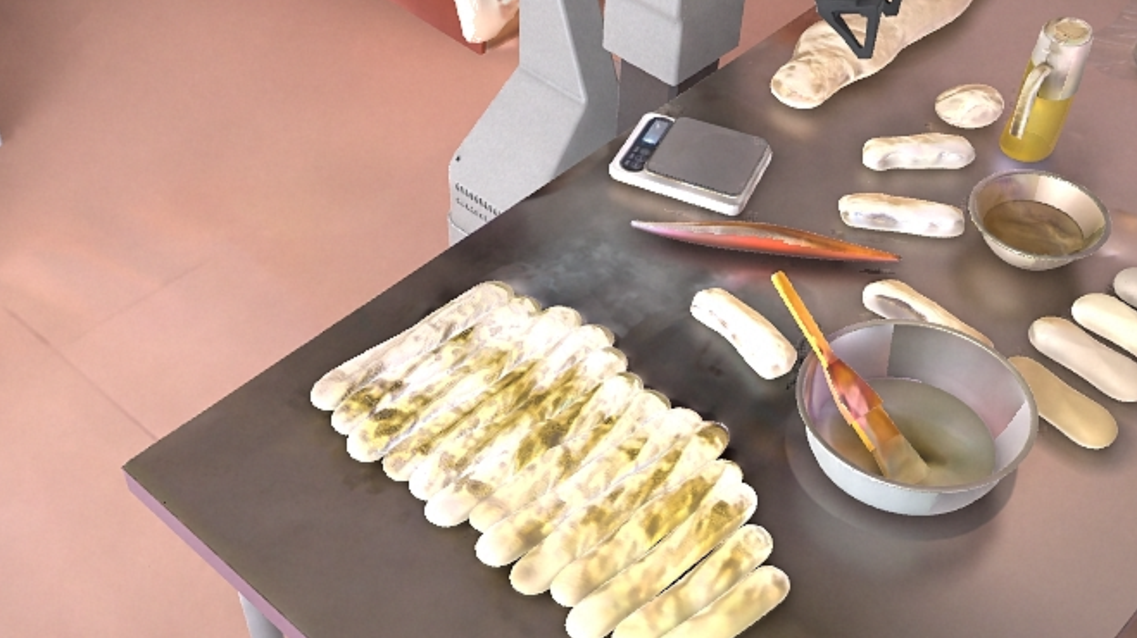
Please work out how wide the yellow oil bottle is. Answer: 0.07 metres
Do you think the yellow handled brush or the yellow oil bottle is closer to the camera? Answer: the yellow handled brush
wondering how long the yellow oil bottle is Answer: 0.18 metres
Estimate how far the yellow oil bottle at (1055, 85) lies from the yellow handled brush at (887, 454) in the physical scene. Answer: 0.59 metres
